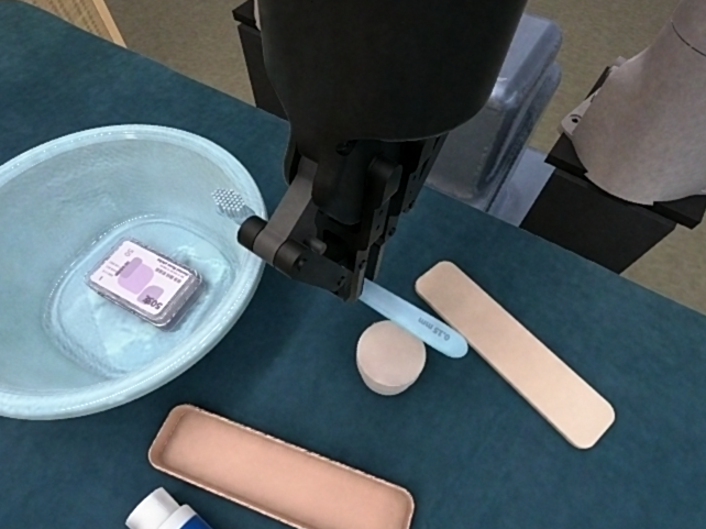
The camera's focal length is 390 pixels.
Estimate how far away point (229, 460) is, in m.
0.311
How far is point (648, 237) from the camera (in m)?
0.449
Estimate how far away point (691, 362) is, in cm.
35.4
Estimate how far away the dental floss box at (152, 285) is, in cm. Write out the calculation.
Real span ≈ 9.9 cm
Edges: (102, 257), (191, 306)
Span in the image = √((191 − 102)² + (306 − 257)²) = 102 px
Distance from the camera = focal length × real span ÷ span in the image = 390 × 9.9 ÷ 102 = 37.9 cm
